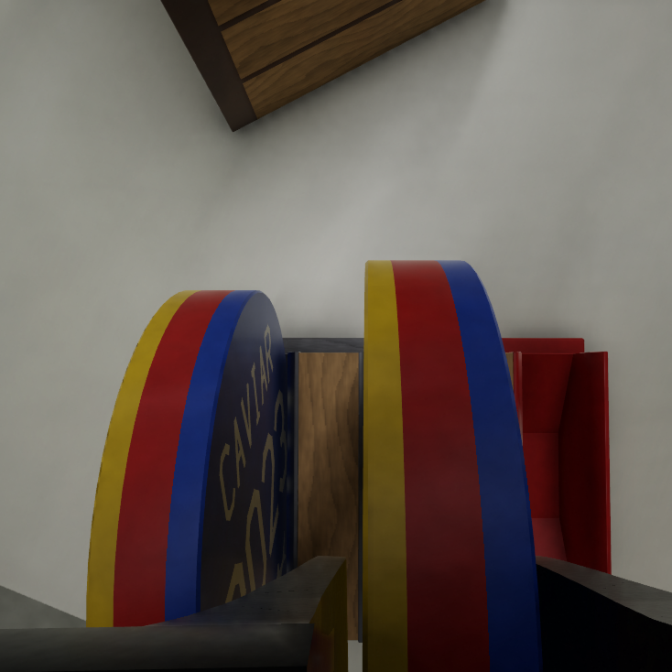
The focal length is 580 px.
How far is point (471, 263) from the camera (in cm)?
24.1
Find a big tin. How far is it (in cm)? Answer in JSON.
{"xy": [442, 619], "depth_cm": 6.4}
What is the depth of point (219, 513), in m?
0.115
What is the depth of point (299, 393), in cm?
19.3
